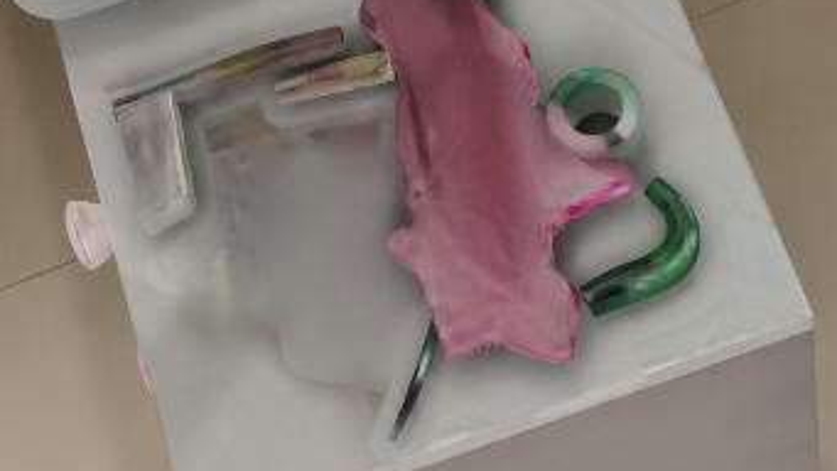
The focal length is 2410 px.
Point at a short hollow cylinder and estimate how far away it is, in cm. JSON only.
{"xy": [590, 89], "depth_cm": 125.8}
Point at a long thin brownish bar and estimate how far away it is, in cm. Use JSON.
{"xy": [263, 57], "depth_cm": 130.8}
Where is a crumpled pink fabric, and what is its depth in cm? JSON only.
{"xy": [462, 214], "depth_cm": 123.2}
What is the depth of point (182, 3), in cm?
134.6
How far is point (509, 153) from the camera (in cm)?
124.7
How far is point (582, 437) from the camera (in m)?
1.247
